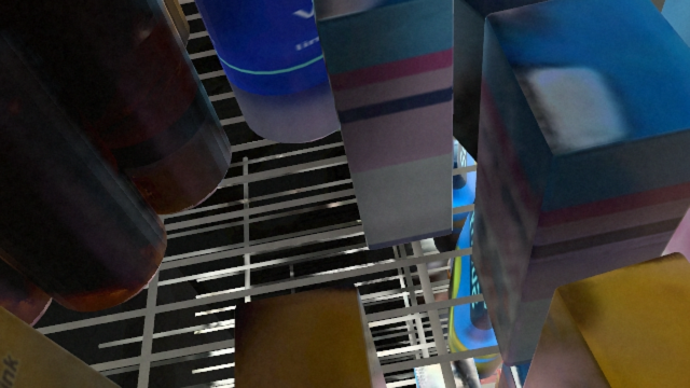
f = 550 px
Query: What's the additional depth of the white wire shelf at pixel (247, 221) compared with the carton at pixel (397, 44)? Reply in plain English.
Result: About 293 mm further away.
Query: Where along the depth axis is the spot at (440, 40), counting from the camera? Reply in plain English.
Result: 153 mm.
Query: How much more remote from the camera is the spot at (130, 255) than the spot at (51, 130)? Reply in plain English.
Result: Estimated 47 mm.
Query: From the camera, how far is the spot at (348, 357)? Reply in plain English.
Result: Maybe 122 mm.
Query: depth of the spot at (571, 101)
Reply in plain English.
Result: 111 mm.
Query: I need to know: is the spot at (606, 72) over 50 mm from the camera?
Result: Yes.
